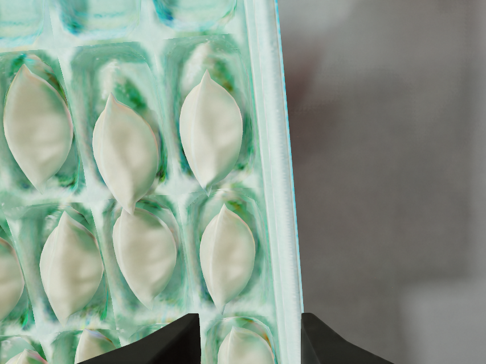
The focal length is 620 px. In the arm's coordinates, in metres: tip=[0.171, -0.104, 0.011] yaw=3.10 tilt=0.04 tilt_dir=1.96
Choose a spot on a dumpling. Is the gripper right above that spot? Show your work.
Dumpling: at (141, 253)
Spot straight below the gripper: (258, 182)
Offset right in the image ≈ -0.050 m
Offset up in the image ≈ -0.029 m
Image right, in the arm's axes = (cos(yaw), sin(yaw)) = (cos(3.10), sin(3.10)) = (-0.999, 0.042)
Image up, in the arm's axes = (-sin(yaw), cos(yaw)) = (-0.042, -0.999)
Move = offset right × image right + offset up × image up = -0.050 × (-0.999, 0.042) + (-0.029) × (-0.042, -0.999) = (0.051, 0.027) m
Goal = tip + move = (0.171, -0.104) + (0.051, 0.027) = (0.222, -0.077) m
Length of the move = √(0.051² + 0.027²) = 0.058 m
Lined up (within 0.02 m)? 0.058 ≥ 0.02, so no
